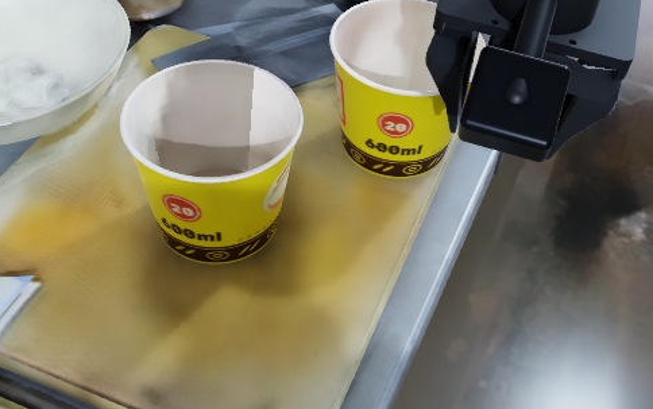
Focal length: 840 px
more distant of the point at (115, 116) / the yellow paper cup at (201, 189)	point at (115, 116)
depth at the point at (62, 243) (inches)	23
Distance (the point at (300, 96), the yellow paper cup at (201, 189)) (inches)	9
